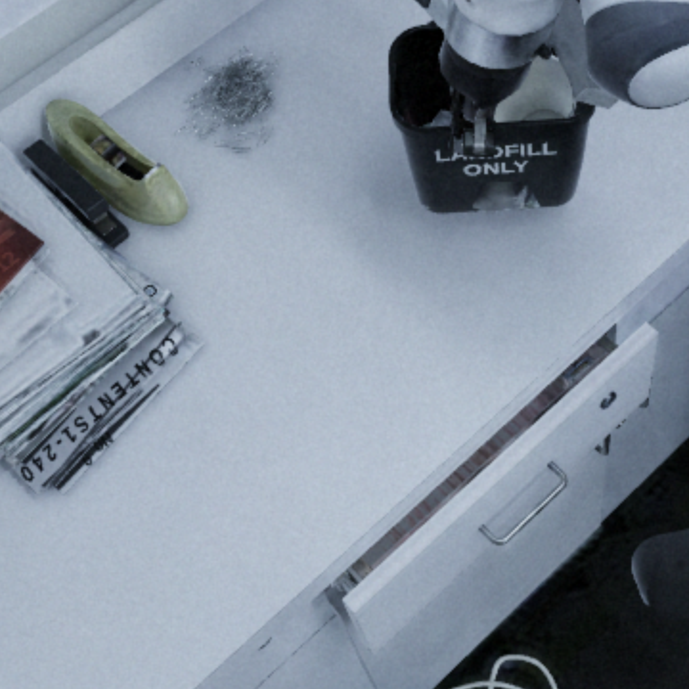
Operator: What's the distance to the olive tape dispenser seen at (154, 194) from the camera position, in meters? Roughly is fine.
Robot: 1.3 m
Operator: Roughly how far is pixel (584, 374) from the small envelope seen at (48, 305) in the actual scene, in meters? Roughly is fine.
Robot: 0.5 m
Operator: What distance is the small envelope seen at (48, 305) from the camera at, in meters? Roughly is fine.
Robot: 1.2 m
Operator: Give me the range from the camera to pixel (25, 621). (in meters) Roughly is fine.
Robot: 1.2 m
